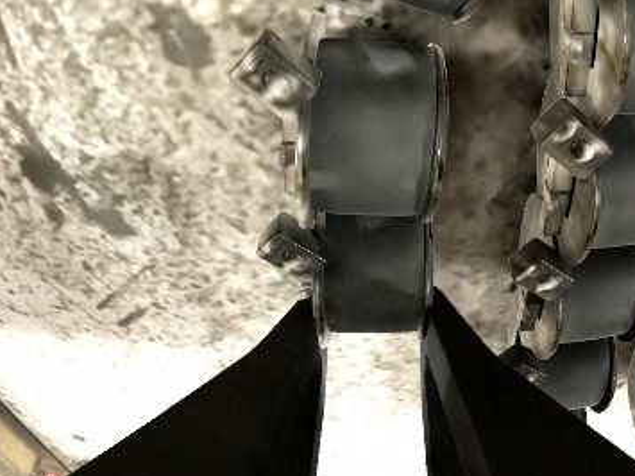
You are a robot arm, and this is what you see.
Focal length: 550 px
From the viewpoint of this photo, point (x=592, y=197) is 0.08 m away.
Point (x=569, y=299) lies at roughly 0.10 m from the camera.
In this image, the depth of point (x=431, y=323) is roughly 0.09 m.
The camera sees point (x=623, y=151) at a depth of 0.08 m.
